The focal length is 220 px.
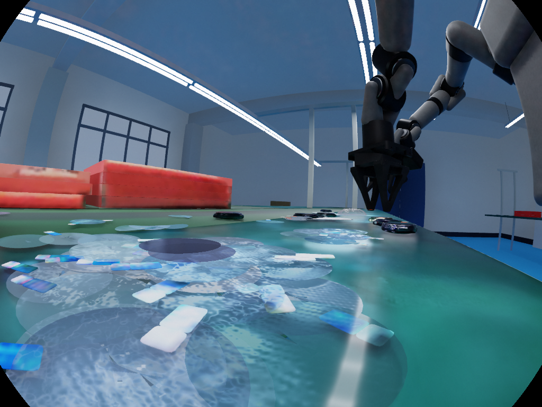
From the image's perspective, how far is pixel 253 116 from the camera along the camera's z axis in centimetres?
205.9

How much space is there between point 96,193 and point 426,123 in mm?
969

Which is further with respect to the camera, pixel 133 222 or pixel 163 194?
pixel 163 194

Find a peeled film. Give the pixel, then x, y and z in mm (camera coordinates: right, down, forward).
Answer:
(175,270), at (-33, 23, 69)

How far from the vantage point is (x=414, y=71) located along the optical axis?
0.251 metres

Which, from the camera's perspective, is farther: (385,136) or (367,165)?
(367,165)

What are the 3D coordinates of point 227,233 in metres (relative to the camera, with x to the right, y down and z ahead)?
(-0.041, 0.029, 0.200)

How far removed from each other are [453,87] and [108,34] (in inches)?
62.27

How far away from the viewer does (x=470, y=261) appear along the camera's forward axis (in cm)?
9.3

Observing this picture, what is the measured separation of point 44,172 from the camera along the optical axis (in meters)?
0.294

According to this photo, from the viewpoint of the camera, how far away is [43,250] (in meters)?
0.068

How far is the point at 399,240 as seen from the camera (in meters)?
0.184

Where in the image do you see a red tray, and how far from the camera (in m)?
(114, 200), 0.438 m

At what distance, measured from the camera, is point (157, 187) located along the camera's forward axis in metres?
0.553

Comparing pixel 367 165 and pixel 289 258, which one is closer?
pixel 289 258

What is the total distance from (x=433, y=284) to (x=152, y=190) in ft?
2.022

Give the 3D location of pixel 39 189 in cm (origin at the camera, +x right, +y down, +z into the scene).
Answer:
(-51.2, -3.0, 28.3)

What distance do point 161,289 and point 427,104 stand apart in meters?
0.781

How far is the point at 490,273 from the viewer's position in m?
0.067
